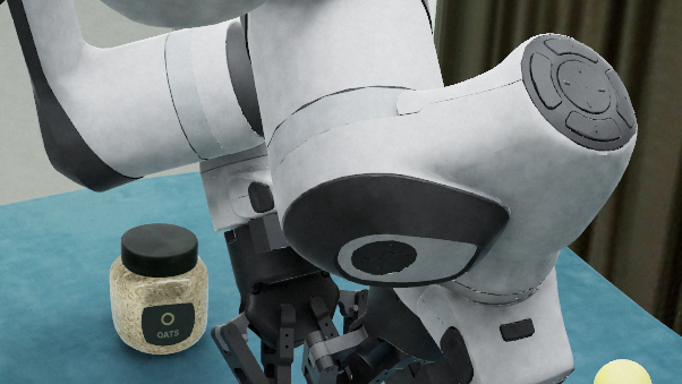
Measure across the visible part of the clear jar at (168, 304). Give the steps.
True size ≈ 8.5 cm
Edges: (111, 304), (208, 304)
Size in pixels = 208 - 111 = 97 px
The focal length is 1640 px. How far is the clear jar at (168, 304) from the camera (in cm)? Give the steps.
Distance = focal length * true size / size in pixels = 1640 * 8.5 / 97 = 143.7 cm
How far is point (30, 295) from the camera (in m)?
1.521
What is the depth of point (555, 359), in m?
0.904
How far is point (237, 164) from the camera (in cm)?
124.4
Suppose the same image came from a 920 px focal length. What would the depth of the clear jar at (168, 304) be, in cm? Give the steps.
Distance = focal length * true size / size in pixels = 920 * 8.5 / 97 = 80.6 cm
